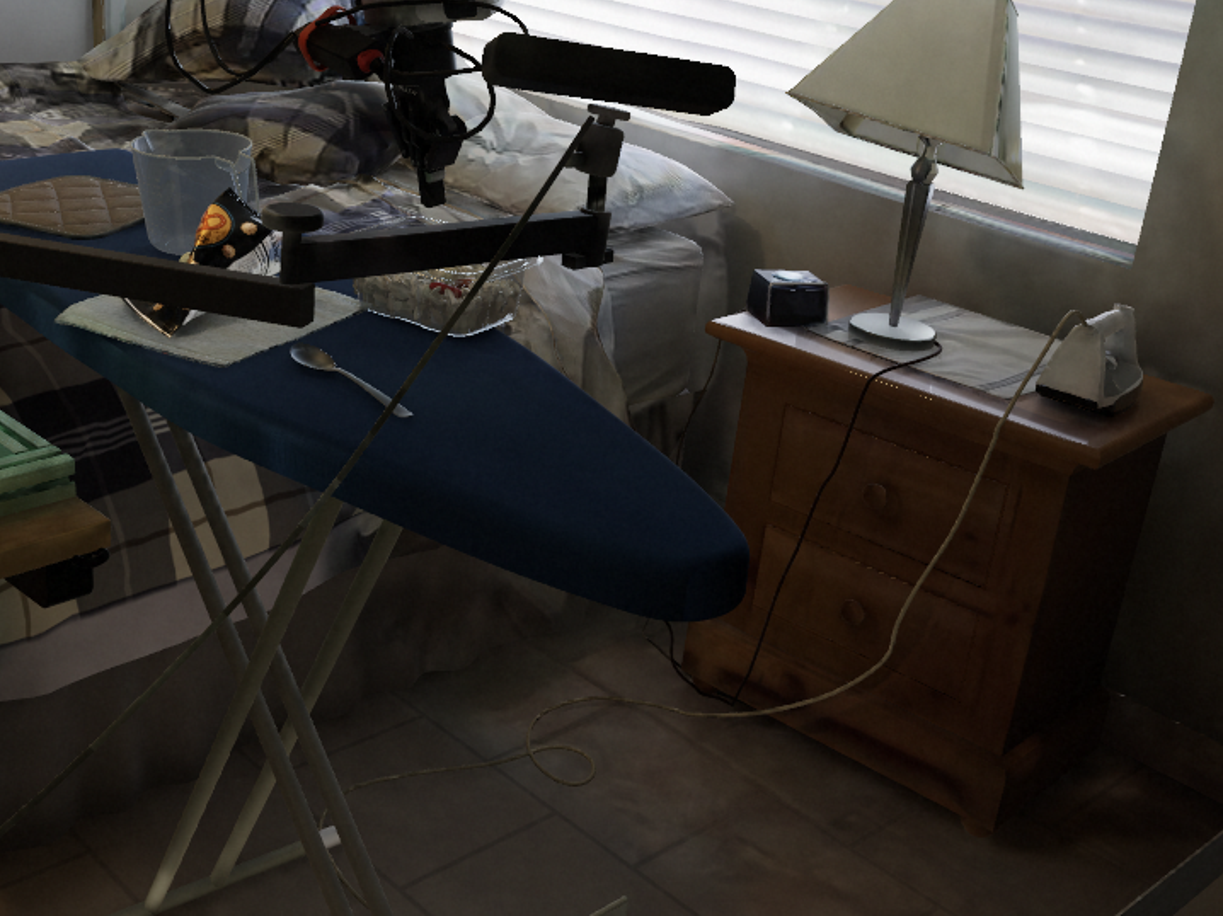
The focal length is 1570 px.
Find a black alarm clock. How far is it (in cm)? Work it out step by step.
Position in the image: (799, 293)
Endpoints: (748, 298), (829, 298)
Size in the image = 829 - 748 = 81 px
True size ≈ 12.6 cm
Distance = focal length * true size / size in the image = 1570 * 12.6 / 81 = 244.2 cm
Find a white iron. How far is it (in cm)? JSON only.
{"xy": [1079, 358], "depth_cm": 216.5}
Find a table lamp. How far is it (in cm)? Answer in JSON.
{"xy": [941, 38], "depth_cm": 217.8}
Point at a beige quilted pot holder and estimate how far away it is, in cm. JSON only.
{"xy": [41, 206], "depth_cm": 187.4}
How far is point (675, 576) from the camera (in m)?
1.144
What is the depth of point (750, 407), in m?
2.501
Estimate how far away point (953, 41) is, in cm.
217.1
